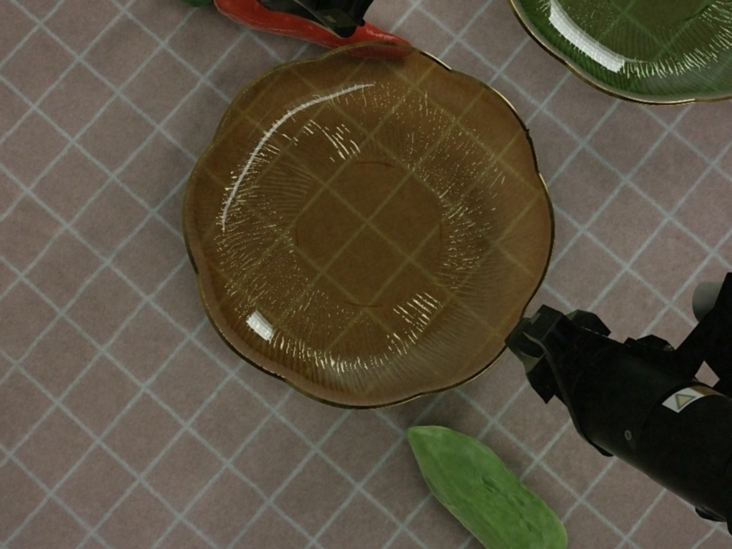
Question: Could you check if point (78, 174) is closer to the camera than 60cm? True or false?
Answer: false

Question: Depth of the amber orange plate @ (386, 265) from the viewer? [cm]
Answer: 78.2cm

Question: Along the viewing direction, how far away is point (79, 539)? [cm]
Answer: 76.0cm

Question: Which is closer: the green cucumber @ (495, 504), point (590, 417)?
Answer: point (590, 417)

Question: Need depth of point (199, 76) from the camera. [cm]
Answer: 80.5cm

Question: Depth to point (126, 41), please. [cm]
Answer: 80.9cm

